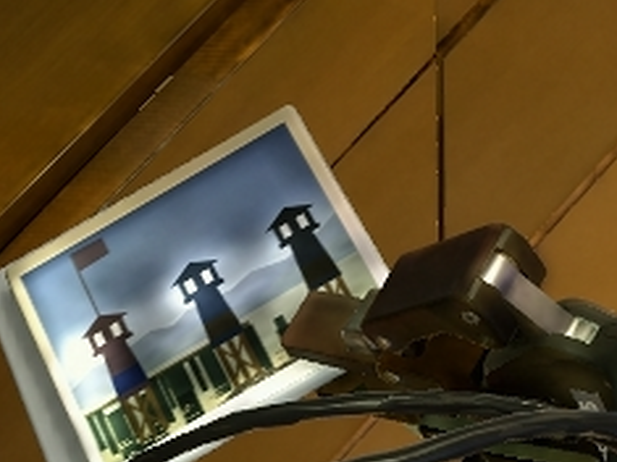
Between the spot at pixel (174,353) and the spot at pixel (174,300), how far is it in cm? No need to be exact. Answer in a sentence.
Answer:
The direct distance between the spot at pixel (174,300) and the spot at pixel (174,353) works out to 2 centimetres.
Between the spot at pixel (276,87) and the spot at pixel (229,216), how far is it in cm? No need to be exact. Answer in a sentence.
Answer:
The direct distance between the spot at pixel (229,216) and the spot at pixel (276,87) works out to 16 centimetres.
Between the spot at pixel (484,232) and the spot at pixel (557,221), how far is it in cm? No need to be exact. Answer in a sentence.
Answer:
The direct distance between the spot at pixel (557,221) and the spot at pixel (484,232) works out to 62 centimetres.
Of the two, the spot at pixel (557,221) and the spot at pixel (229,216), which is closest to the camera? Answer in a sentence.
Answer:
Weighing the spot at pixel (557,221) against the spot at pixel (229,216) for camera distance, the nearer is the spot at pixel (229,216).
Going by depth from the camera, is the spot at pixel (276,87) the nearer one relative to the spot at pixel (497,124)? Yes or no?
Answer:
Yes
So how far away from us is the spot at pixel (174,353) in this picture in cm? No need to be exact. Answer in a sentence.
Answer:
Looking through the camera, the spot at pixel (174,353) is about 98 centimetres away.
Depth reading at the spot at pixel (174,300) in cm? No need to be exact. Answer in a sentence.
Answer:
Looking through the camera, the spot at pixel (174,300) is about 100 centimetres away.
